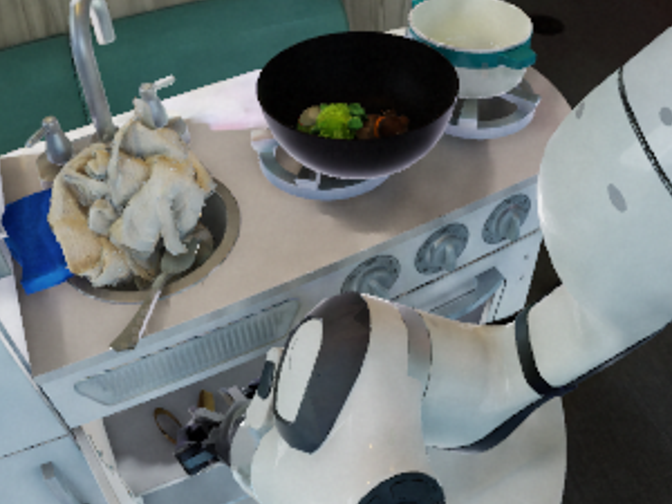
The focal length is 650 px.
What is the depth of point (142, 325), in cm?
44.2
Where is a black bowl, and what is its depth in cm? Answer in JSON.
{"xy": [330, 75], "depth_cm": 62.0}
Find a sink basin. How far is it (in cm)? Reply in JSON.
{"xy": [222, 222], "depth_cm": 58.3}
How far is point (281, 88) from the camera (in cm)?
59.1
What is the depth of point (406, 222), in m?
0.536
